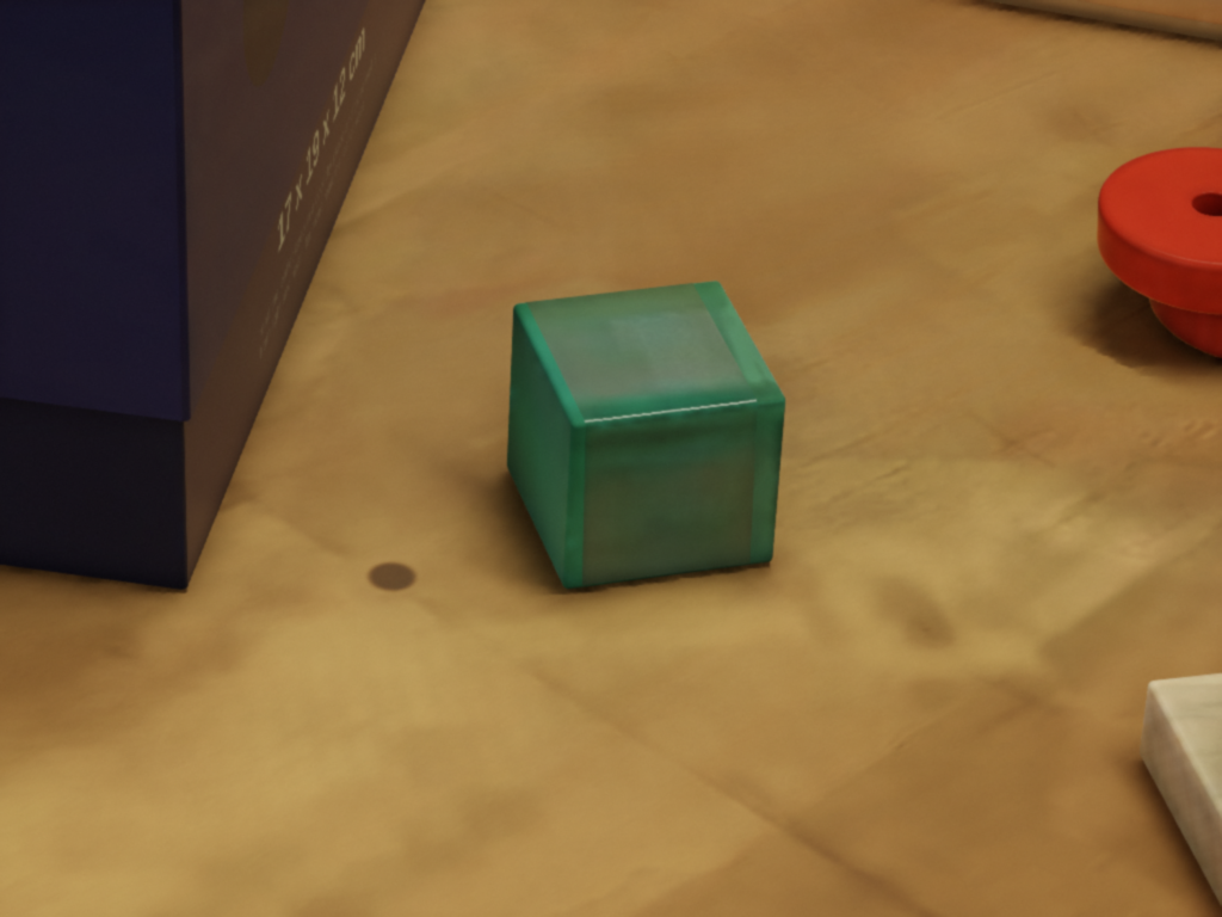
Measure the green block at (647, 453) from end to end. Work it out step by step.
Real size ≈ 4.4 cm
Edges: (629, 290), (662, 576)
Size in pixels = sqrt((662 - 629)^2 + (576 - 290)^2) = 288 px
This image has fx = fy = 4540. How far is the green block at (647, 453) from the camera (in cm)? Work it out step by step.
Depth = focal length * real size / size in pixels = 4540 * 4.4 / 288 = 69.4 cm
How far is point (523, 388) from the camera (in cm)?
67.4
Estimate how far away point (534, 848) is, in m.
0.617
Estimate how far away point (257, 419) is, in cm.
69.9
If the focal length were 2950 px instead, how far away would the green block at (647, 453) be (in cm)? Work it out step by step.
Depth = focal length * real size / size in pixels = 2950 * 4.4 / 288 = 45.1 cm
